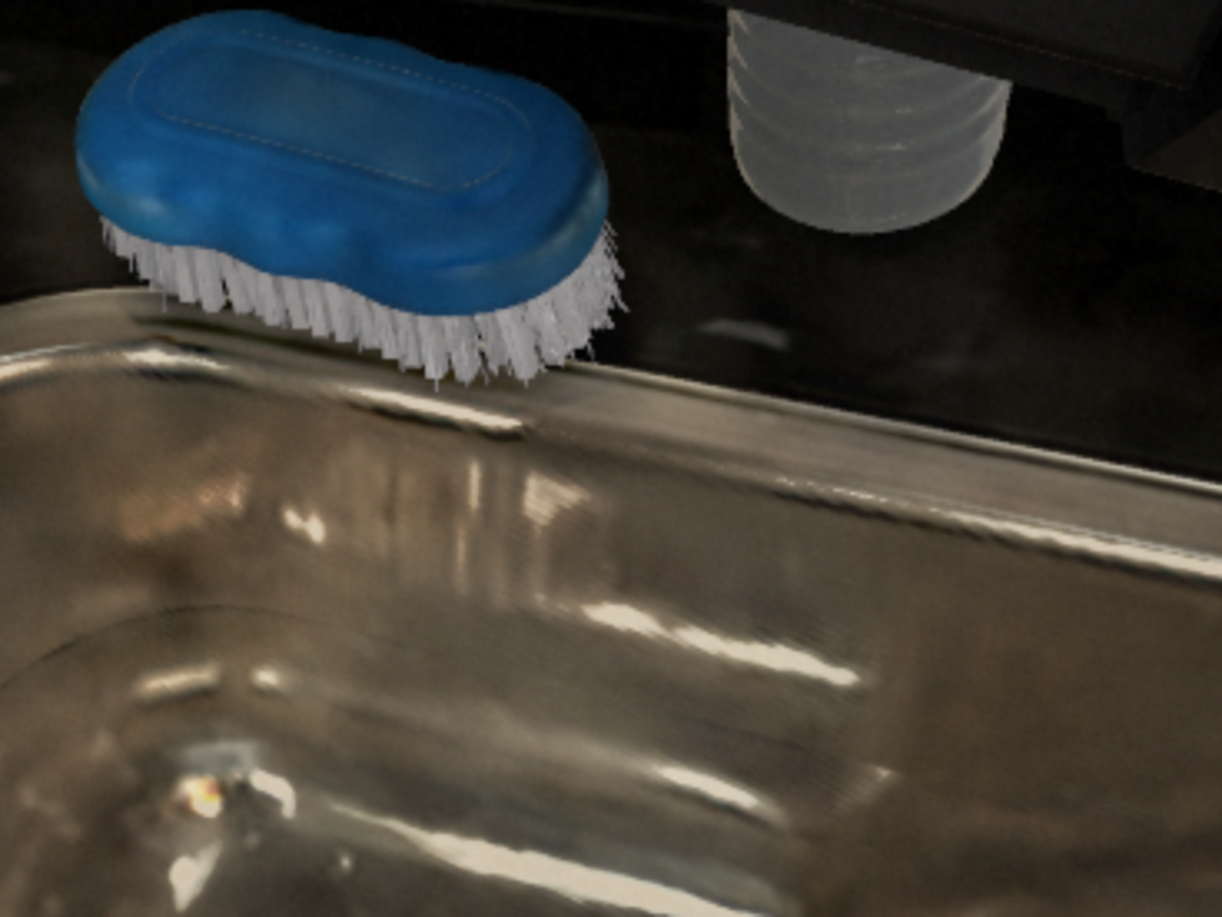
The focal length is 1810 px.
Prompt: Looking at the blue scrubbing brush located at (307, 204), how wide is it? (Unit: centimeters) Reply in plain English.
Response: 7.1 cm

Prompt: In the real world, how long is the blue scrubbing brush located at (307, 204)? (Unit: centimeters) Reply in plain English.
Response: It measures roughly 13.1 cm.

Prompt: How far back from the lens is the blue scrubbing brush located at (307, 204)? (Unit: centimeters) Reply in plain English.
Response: Close to 39.1 cm.

